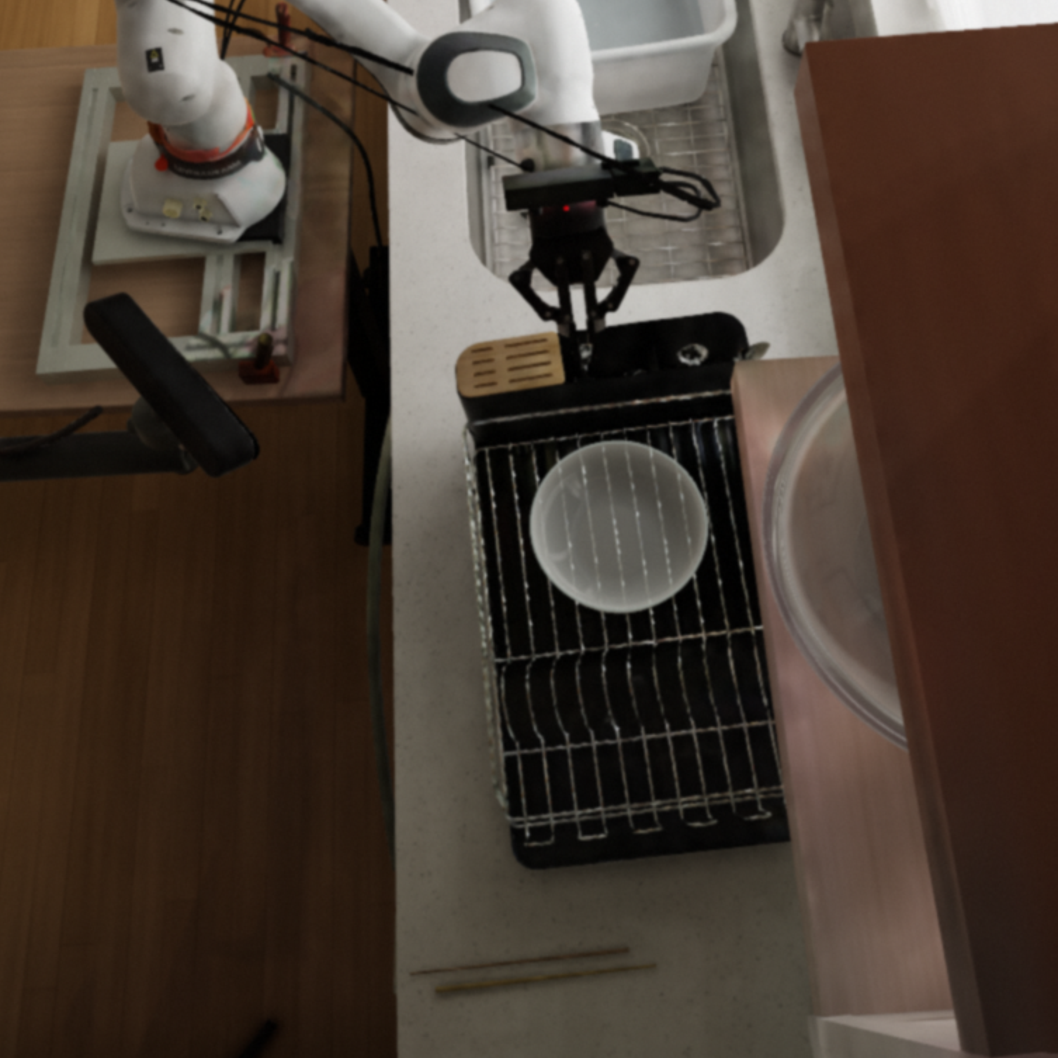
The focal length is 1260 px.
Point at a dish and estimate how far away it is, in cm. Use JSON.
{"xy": [589, 543], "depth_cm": 131.4}
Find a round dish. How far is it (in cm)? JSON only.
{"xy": [859, 708], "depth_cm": 73.1}
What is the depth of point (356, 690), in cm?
225.7
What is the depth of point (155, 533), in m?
2.400
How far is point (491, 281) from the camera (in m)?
1.558
